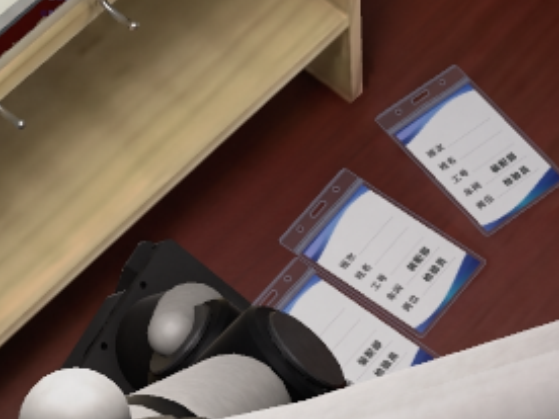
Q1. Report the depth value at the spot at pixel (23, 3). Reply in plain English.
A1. The estimated depth of the spot at pixel (23, 3) from the camera is 1.02 metres.

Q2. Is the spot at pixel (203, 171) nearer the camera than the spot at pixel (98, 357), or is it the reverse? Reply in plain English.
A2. Between the spot at pixel (203, 171) and the spot at pixel (98, 357), the lens is nearest to the spot at pixel (98, 357).

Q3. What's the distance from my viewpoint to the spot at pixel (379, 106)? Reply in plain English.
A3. Measured from the camera, the spot at pixel (379, 106) is 1.41 metres away.

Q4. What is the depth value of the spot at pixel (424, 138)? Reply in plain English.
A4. The estimated depth of the spot at pixel (424, 138) from the camera is 1.39 metres.

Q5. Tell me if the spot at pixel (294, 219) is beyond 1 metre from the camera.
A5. Yes.

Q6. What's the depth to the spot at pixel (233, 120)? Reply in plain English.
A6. The distance from the camera to the spot at pixel (233, 120) is 1.28 metres.

